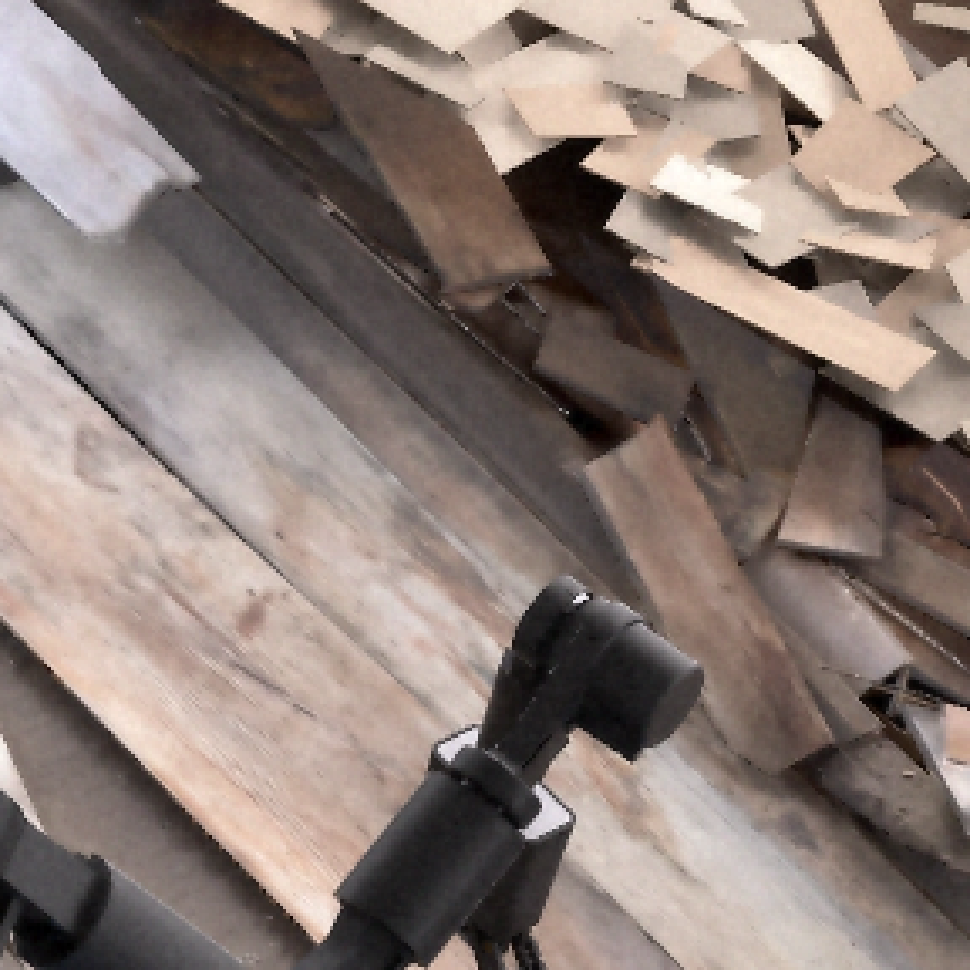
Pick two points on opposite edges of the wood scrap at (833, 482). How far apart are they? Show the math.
Physical size ≈ 6.3 cm
Edges: (798, 471), (885, 498)
Apparent size = √((885 - 798)² + (498 - 471)²) = 91 px
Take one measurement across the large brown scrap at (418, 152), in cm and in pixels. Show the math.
Physical size ≈ 8.0 cm
Edges: (375, 178), (467, 124)
Apparent size = √((467 - 375)² + (178 - 124)²) = 107 px
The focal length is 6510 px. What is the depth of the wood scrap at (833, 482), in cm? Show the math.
Depth = focal length × physical size / apparent size = 6510 × 6.3 / 91 = 450.7 cm
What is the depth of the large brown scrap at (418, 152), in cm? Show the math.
Depth = focal length × physical size / apparent size = 6510 × 8.0 / 107 = 486.7 cm
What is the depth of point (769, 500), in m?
4.553
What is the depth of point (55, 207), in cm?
468.5
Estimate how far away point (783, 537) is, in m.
4.516
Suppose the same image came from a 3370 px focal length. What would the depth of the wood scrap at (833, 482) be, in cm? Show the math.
Depth = focal length × physical size / apparent size = 3370 × 6.3 / 91 = 233.3 cm
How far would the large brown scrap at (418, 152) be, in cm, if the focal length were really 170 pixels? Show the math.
Depth = focal length × physical size / apparent size = 170 × 8.0 / 107 = 12.7 cm
